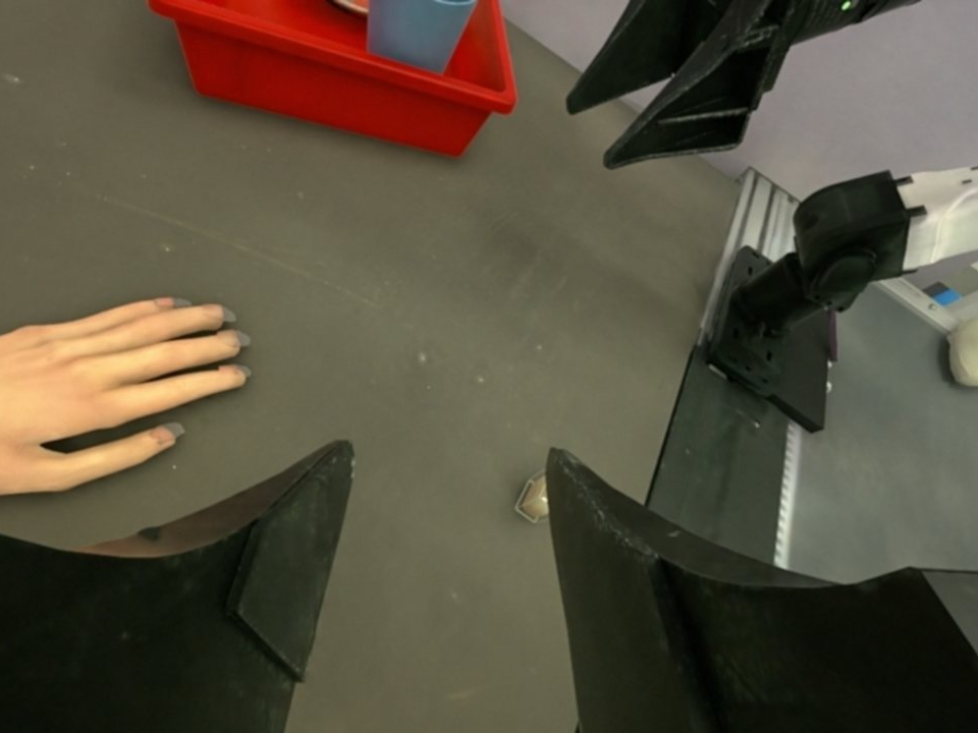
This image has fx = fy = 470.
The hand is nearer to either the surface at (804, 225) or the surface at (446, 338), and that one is the surface at (446, 338).
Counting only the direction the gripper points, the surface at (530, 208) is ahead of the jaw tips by 377 mm.
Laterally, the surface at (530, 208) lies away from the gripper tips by 71 mm to the right.
